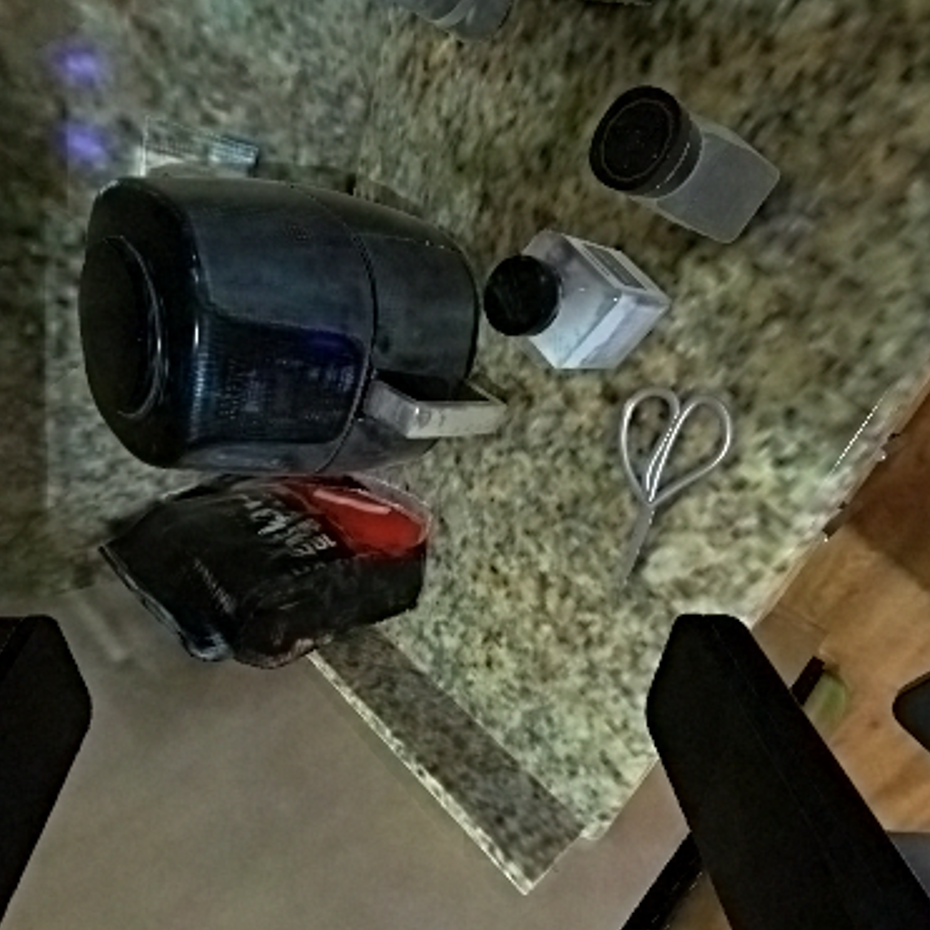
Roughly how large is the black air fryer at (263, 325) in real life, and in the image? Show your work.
Physical size ≈ 36.5 cm
Opposite edges: (80, 325), (480, 325)
Size in pixels = 480 - 80 = 400 px
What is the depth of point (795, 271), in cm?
43.9
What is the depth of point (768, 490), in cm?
47.4
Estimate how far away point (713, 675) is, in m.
0.069
